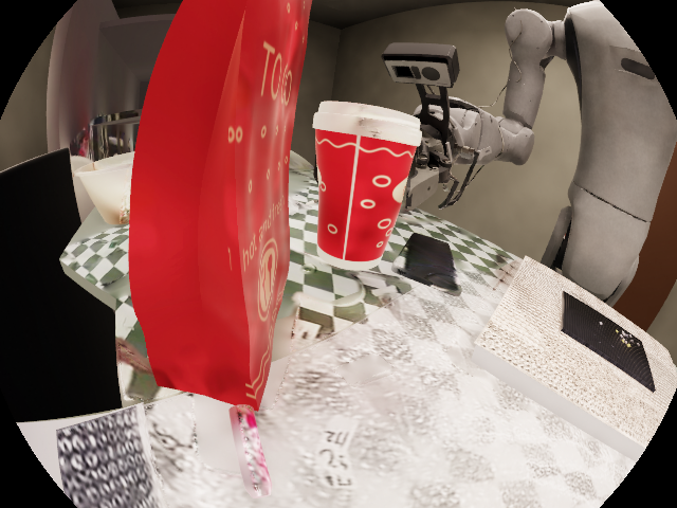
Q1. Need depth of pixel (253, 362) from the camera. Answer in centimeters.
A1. 13.0 cm.

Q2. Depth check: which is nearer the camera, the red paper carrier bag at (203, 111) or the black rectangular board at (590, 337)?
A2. The red paper carrier bag.

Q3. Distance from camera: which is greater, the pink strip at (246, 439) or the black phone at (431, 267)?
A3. The black phone.

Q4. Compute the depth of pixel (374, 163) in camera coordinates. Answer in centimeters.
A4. 15.7 cm.

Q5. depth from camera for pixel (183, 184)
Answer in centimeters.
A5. 9.1 cm.

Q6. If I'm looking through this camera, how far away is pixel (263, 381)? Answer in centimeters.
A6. 14.4 cm.

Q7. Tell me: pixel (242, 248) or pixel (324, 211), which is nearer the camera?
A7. Pixel (242, 248).

